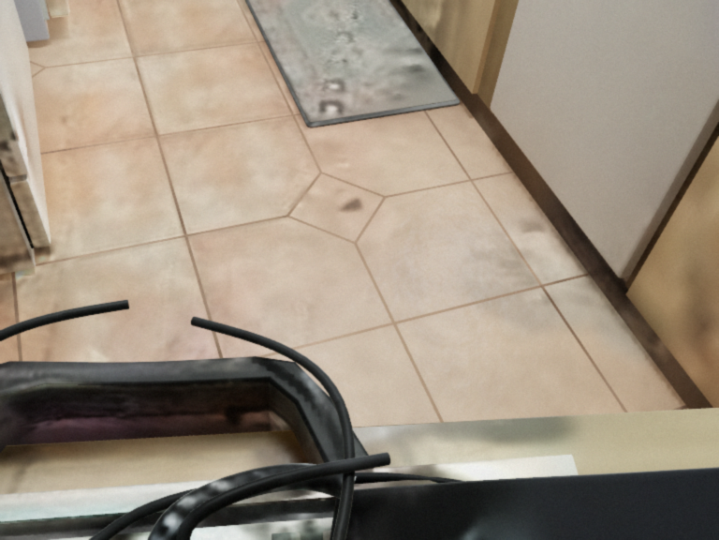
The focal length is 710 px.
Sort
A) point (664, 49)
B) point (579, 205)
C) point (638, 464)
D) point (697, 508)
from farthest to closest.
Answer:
point (579, 205) > point (664, 49) > point (638, 464) > point (697, 508)

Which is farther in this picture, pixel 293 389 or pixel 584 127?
pixel 584 127

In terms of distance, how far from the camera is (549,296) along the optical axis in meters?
1.589

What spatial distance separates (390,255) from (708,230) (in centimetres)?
66.5

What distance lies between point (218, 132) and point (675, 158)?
1.115 meters

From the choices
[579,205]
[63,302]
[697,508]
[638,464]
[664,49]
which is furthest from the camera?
[579,205]

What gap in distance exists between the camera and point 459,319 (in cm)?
152.5

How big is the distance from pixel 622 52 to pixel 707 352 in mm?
579

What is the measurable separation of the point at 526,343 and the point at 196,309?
2.292ft

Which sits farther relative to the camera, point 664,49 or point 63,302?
point 63,302

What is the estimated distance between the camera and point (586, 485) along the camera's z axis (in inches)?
13.41

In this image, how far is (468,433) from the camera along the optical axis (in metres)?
0.407

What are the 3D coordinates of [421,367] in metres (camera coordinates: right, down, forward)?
(0.126, 0.198, 1.435)

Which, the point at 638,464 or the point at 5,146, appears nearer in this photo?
the point at 638,464

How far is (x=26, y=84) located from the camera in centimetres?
168.9

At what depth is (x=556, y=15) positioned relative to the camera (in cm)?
149.0

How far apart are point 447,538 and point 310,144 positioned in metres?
1.608

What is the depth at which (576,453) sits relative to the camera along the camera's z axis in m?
0.403

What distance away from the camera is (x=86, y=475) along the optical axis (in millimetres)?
377

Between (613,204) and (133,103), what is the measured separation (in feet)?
4.108

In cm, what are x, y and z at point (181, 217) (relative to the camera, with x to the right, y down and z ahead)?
(-41.4, -12.0, 164.2)

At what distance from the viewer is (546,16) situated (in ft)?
4.997

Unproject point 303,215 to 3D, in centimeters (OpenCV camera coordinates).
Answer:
(-13.3, -13.0, 168.5)
